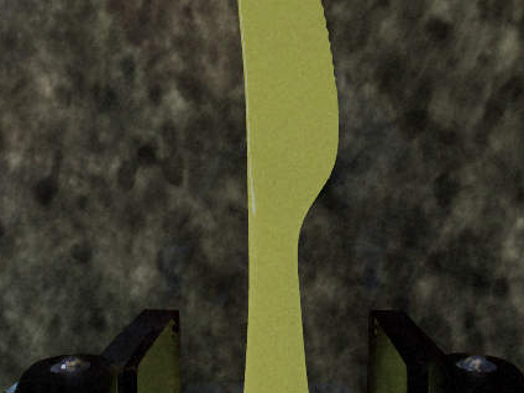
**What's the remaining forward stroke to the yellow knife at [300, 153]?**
2.3 centimetres

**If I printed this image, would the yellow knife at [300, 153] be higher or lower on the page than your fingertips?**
higher

